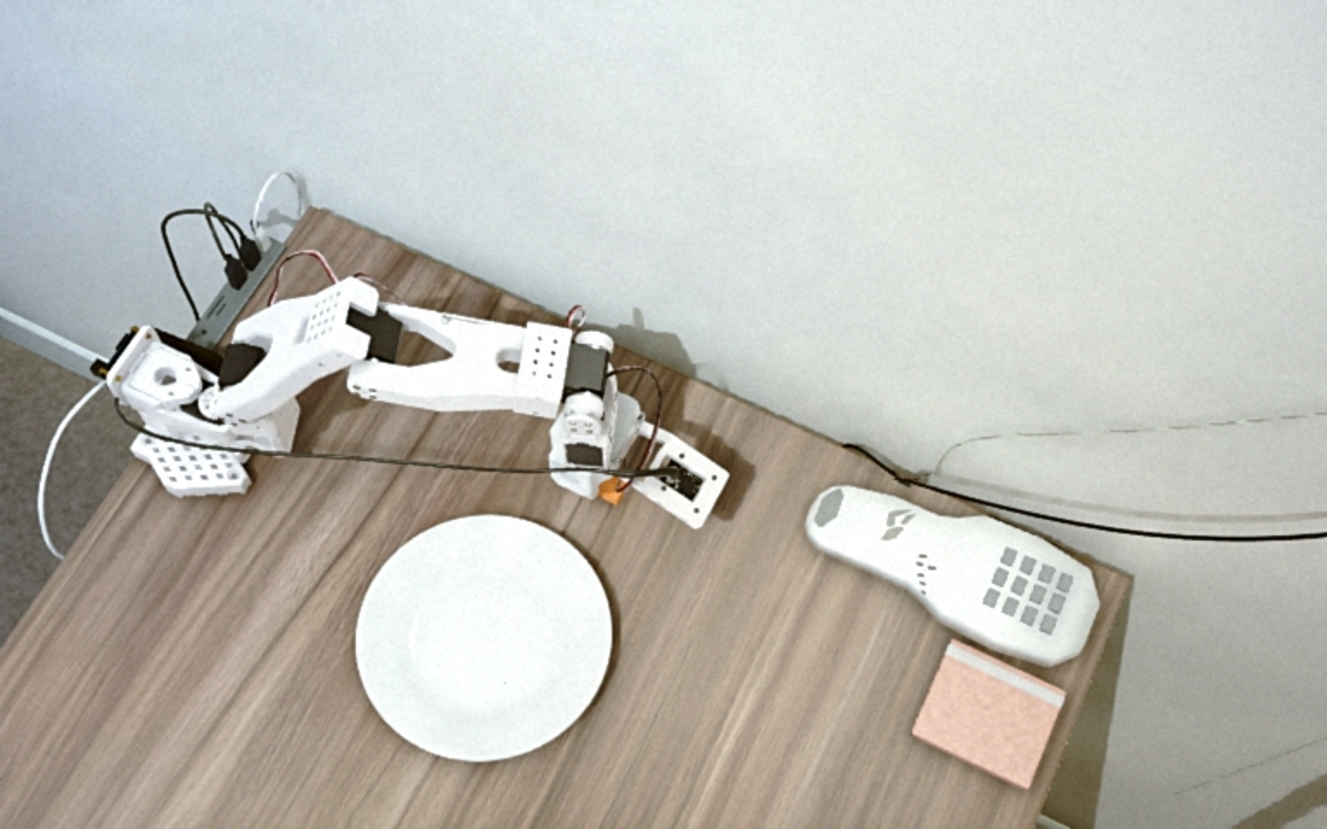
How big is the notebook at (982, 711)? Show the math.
Real size ≈ 8.5 cm
Edges: (930, 687), (1046, 741)
Size in pixels = sqrt((1046 - 930)^2 + (741 - 687)^2) = 128 px
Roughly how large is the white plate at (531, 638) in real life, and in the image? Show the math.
Real size ≈ 17.3 cm
Edges: (355, 638), (611, 638)
Size in pixels = 611 - 355 = 256 px
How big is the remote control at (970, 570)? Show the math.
Real size ≈ 20.9 cm
Edges: (819, 495), (1090, 630)
Size in pixels = sqrt((1090 - 819)^2 + (630 - 495)^2) = 303 px
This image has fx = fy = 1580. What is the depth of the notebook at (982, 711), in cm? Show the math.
Depth = focal length * real size / size in pixels = 1580 * 8.5 / 128 = 104.9 cm
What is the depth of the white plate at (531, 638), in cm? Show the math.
Depth = focal length * real size / size in pixels = 1580 * 17.3 / 256 = 106.8 cm
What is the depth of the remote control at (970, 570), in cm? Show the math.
Depth = focal length * real size / size in pixels = 1580 * 20.9 / 303 = 109.0 cm
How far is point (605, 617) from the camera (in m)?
1.085
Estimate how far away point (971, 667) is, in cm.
108.9
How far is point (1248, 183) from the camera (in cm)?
75.9
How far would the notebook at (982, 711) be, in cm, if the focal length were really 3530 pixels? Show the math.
Depth = focal length * real size / size in pixels = 3530 * 8.5 / 128 = 234.4 cm
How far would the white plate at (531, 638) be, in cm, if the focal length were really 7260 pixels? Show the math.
Depth = focal length * real size / size in pixels = 7260 * 17.3 / 256 = 490.6 cm
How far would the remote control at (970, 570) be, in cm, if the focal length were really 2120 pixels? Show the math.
Depth = focal length * real size / size in pixels = 2120 * 20.9 / 303 = 146.2 cm
